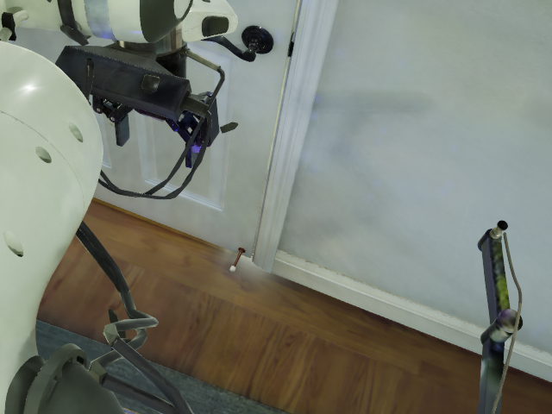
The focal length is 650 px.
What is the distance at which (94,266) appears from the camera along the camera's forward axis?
1956mm

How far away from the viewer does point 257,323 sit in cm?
192.1

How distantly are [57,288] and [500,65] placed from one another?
54.68 inches

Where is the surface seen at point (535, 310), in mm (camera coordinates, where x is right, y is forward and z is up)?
(673, 1678, -270)

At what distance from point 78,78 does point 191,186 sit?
118.2 centimetres

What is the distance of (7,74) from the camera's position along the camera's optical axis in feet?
1.13

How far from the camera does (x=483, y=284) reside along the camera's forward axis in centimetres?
166.4

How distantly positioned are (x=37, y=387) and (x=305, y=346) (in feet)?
5.43

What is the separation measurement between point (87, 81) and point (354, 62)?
74.3 centimetres

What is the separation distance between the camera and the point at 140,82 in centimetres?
61.6

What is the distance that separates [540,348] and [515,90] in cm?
96.8

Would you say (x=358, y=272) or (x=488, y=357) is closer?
(x=488, y=357)

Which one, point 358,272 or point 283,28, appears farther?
point 358,272

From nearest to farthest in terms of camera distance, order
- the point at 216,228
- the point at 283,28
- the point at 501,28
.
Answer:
the point at 501,28, the point at 283,28, the point at 216,228

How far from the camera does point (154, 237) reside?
2.03 metres

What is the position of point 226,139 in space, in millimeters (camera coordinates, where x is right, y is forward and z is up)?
(-121, 1574, 165)

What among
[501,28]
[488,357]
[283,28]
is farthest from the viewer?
[283,28]

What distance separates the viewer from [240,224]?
1871 mm

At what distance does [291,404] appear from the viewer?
180.7 cm

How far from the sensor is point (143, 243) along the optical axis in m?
2.02

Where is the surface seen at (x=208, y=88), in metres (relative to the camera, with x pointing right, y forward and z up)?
(-0.150, 1.434, 0.263)

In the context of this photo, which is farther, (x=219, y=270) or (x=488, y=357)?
(x=219, y=270)

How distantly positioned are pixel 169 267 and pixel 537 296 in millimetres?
1048
